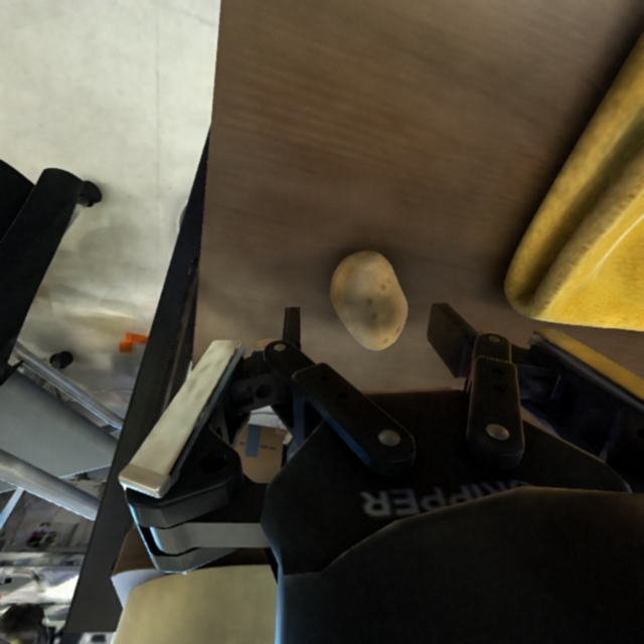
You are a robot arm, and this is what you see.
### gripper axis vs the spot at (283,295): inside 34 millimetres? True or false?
False.

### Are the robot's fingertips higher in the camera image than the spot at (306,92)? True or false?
False.

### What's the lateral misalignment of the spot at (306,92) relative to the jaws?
Left 2.8 centimetres.

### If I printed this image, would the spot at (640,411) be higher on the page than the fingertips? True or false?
False.

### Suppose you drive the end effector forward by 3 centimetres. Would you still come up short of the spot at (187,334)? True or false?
True.

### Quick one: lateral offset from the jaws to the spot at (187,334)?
Left 11.7 centimetres.

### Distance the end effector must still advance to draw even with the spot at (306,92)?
1.2 centimetres.

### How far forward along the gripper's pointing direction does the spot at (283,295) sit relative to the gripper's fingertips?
3.5 centimetres.

